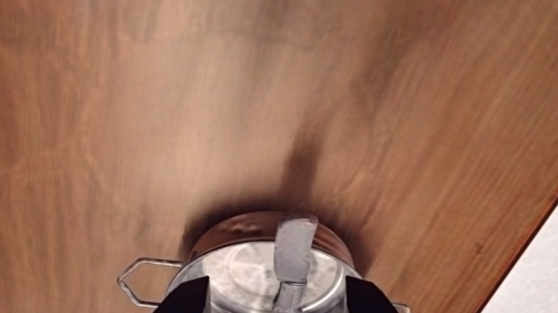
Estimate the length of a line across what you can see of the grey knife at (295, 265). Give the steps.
Physical size ~ 1.6 cm
Edges: (273, 262), (309, 268)
Size in pixels = sqrt((309 - 273)**2 + (268 - 262)**2) = 36 px
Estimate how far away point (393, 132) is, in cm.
22.5
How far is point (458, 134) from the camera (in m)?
0.225
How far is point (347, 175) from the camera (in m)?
0.238
